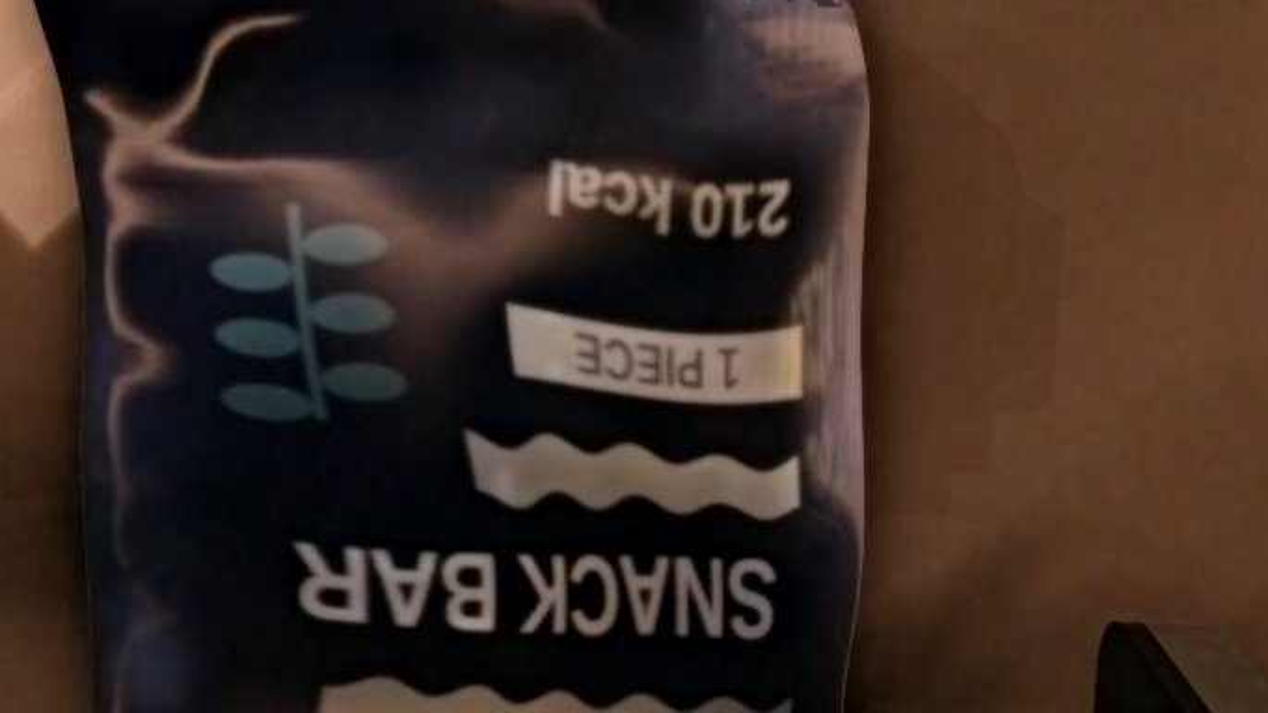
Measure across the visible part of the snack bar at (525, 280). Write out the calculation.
Actual size ≈ 6.1 cm
Opposite edges: (86, 280), (861, 280)
Size in the image = 861 - 86 = 775 px
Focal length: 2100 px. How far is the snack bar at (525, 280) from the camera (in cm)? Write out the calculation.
Depth = focal length × actual size / size in the image = 2100 × 6.1 / 775 = 16.5 cm
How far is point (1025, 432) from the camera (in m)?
0.180
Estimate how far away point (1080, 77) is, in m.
0.175
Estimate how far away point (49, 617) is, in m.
0.180
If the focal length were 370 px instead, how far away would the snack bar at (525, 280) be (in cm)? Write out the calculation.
Depth = focal length × actual size / size in the image = 370 × 6.1 / 775 = 2.9 cm
